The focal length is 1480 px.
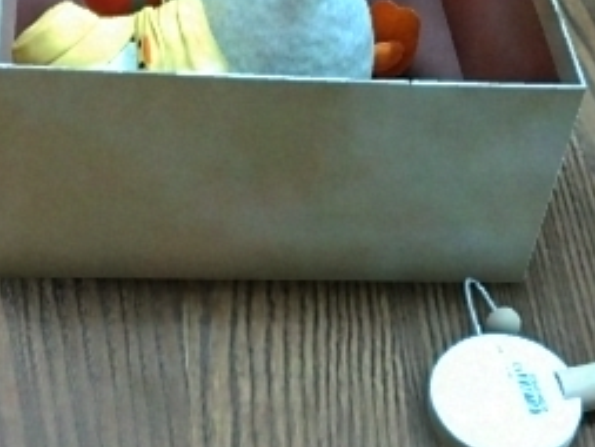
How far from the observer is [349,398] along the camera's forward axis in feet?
1.602

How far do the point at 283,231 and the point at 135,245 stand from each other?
0.050 meters

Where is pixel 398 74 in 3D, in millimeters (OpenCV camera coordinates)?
(42, -61, 605)

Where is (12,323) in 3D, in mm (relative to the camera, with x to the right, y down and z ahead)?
(-94, 33, 495)

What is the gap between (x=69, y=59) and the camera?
1.739ft

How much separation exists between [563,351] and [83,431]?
16.8cm

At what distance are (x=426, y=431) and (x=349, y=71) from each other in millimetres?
137

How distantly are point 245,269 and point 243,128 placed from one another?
65mm

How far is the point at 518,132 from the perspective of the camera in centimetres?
48.4

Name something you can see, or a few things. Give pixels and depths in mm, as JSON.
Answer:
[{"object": "white rattle drum", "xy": [504, 401], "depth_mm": 481}]

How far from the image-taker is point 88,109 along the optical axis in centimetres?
46.0

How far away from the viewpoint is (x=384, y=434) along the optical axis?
1.573 feet

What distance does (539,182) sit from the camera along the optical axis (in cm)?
50.1

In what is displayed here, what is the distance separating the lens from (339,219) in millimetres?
504

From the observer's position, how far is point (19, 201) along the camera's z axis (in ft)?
1.588
